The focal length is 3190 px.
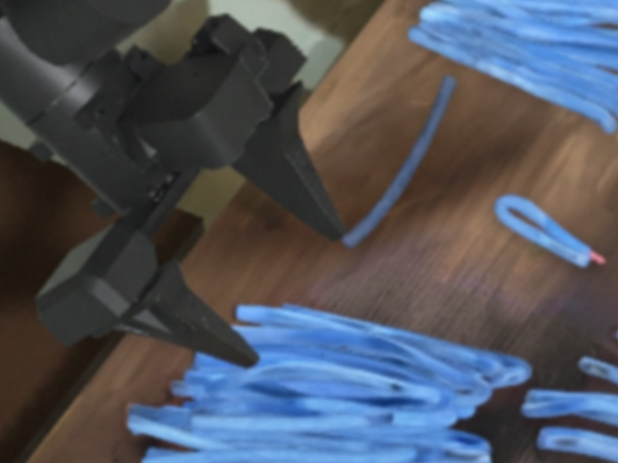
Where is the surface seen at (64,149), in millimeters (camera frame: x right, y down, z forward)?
(-115, -39, 1511)

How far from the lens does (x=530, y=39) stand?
6.704ft

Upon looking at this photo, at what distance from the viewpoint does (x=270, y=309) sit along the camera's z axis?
1868mm

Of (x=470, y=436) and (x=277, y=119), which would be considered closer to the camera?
(x=277, y=119)

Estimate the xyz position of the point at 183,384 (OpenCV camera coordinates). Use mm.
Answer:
(-73, 89, 1861)

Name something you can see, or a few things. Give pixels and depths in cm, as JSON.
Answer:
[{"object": "long doubled pipe cleaner", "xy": [420, 395], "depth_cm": 181.1}, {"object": "blue pipe cleaner", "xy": [573, 76], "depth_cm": 201.2}]

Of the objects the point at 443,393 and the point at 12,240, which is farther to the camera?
the point at 12,240

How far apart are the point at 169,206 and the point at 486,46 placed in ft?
1.799

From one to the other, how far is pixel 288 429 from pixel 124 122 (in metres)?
0.371

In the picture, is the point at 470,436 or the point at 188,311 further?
the point at 470,436

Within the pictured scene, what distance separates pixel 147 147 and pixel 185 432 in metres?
0.374

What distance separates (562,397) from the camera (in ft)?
6.007

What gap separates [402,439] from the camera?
1824 millimetres

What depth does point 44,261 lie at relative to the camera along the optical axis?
236.6 centimetres

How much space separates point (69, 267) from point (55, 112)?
0.073 metres

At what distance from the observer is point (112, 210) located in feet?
5.041

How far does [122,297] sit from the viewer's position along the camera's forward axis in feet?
4.808

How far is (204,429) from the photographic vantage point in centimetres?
182.4
